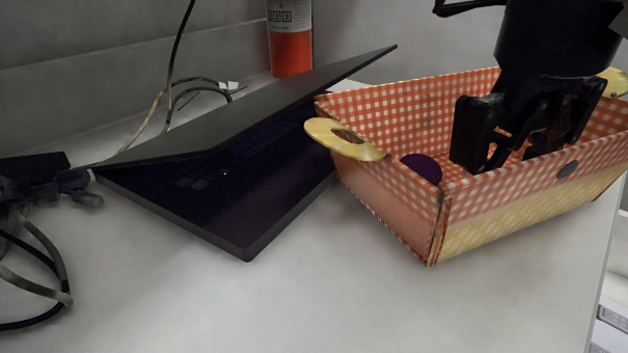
How far does the laptop near [273, 174] lie from the point of view of this shot? Tell me briefly. Looks like 38 cm.
nearer the camera? the point at [285, 61] or the power adapter cables near [26, 174]
Tell me briefly. The power adapter cables near [26, 174] is closest.
Which one's nearer, the point at [375, 111] or the point at [351, 241]? Tell me briefly. The point at [351, 241] is closer to the camera.
How far from the camera would you say the point at [221, 237] is? Tell me briefly. Close to 30 cm.
The point at [221, 288] and the point at [119, 347]: which is further from the camera? Tell me briefly. The farther one is the point at [221, 288].
What's the depth to the point at [348, 212]? Tell me briefly. About 35 cm.
If you stretched a string from the laptop near [273, 174] straight to the power adapter cables near [26, 174], how long would it be? Tell me briefly. They're about 26 cm apart.
